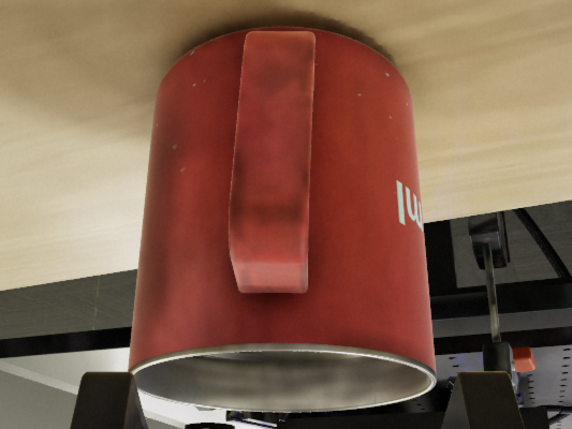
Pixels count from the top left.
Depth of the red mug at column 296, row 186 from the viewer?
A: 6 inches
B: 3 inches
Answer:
A
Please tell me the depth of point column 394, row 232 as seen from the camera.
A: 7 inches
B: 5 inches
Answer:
A
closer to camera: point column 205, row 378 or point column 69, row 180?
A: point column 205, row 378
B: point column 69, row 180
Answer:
A
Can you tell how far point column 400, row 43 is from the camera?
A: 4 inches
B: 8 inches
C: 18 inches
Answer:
B
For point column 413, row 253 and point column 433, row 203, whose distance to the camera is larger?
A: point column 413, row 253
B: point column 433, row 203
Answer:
B
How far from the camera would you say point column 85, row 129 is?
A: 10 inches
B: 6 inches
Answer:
A
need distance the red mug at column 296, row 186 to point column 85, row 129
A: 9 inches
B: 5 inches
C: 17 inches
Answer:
B
